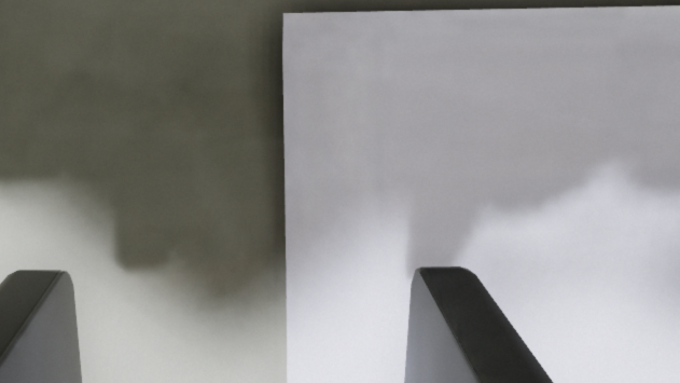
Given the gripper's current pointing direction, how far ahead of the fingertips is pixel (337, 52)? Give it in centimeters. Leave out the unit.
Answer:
2.3
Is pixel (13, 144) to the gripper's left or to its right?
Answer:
left
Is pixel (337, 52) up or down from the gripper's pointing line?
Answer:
up
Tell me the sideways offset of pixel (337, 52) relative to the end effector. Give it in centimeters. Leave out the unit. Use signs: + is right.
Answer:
1.2
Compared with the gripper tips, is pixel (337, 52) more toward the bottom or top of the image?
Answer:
top
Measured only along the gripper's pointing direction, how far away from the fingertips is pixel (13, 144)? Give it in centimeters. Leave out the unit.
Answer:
2.8
